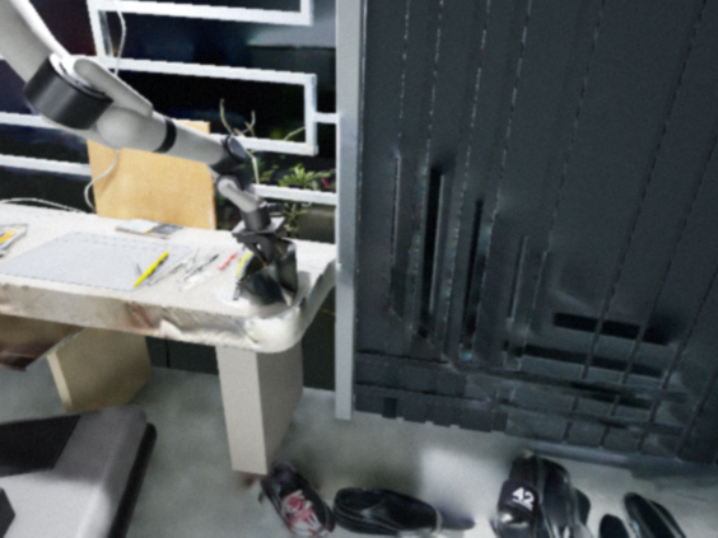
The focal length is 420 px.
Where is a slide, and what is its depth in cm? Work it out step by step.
Pixel: (511, 513)
Endpoints: (499, 493), (537, 493)
Size in the image = 537 - 499 = 38 px
Physical size: about 9.7 cm
Depth = focal length * physical size / size in the image = 420 * 9.7 / 38 = 107.2 cm
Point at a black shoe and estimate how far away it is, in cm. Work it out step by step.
Pixel: (378, 514)
Endpoints: (335, 497), (436, 523)
Size in the image = sqrt((436 - 335)^2 + (523 - 497)^2) = 104 px
Physical size: about 25.9 cm
Depth = focal length * physical size / size in the image = 420 * 25.9 / 104 = 104.6 cm
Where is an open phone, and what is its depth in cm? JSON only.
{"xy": [4, 237], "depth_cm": 104.9}
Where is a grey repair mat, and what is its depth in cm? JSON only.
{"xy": [98, 267], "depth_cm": 99.0}
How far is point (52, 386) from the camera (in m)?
1.376
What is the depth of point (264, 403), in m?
1.056
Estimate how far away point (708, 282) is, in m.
1.042
